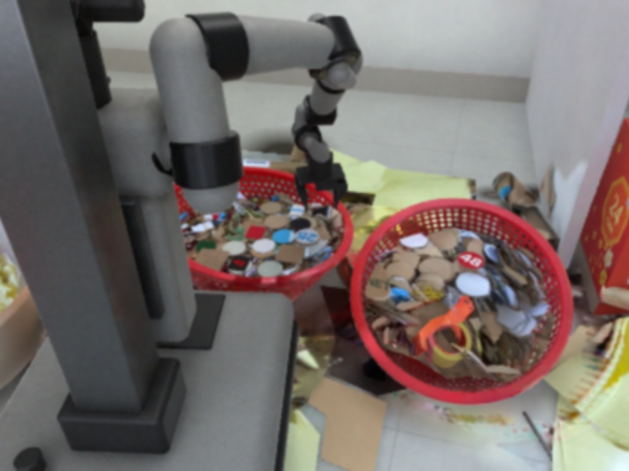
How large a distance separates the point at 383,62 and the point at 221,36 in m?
1.85

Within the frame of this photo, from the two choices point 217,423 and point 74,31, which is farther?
point 217,423

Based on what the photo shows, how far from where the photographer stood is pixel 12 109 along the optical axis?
0.58 meters

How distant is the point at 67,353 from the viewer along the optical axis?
2.603 ft

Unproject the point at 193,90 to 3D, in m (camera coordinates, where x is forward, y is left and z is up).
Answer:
(0.719, 0.149, 0.180)

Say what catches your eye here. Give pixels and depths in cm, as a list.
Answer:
- red basket [547, 364]: 109.9 cm
- brown card [361, 417]: 116.5 cm

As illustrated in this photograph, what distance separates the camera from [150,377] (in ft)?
2.92

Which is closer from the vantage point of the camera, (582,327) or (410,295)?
(410,295)

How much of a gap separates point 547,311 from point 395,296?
30.6cm

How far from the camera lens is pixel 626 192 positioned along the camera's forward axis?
1287 millimetres

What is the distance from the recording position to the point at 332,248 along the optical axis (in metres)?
1.36

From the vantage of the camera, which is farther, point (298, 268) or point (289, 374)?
point (298, 268)

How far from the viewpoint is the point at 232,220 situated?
146.7cm

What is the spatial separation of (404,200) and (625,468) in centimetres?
83.0

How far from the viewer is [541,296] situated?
3.960ft

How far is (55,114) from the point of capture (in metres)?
0.59

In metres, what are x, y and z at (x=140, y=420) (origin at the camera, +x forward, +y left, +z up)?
(0.853, 0.255, -0.271)

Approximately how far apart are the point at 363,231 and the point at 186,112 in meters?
0.87
